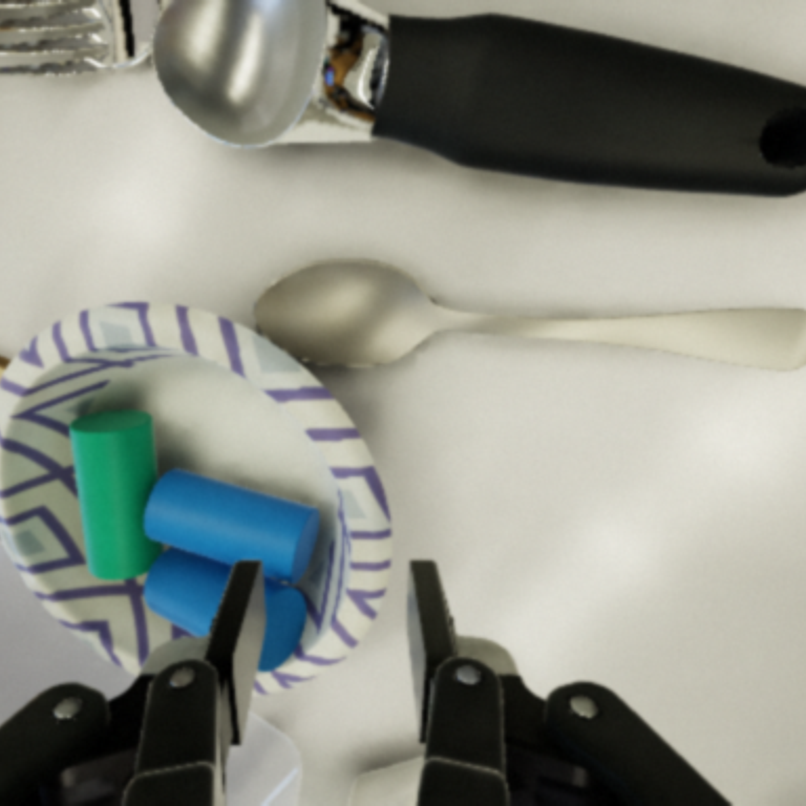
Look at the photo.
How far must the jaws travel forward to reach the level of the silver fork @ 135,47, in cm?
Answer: 7.1 centimeters
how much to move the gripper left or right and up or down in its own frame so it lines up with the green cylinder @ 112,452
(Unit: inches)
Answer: left: 3.2 inches, then up: 0.7 inches
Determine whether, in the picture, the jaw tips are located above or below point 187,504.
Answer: below
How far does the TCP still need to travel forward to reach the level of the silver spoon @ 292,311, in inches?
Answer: 2.2 inches
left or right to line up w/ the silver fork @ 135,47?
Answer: left
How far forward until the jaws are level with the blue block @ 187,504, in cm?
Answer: 5.3 centimeters
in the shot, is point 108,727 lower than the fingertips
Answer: yes
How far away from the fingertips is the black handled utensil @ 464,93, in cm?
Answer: 13.1 centimeters
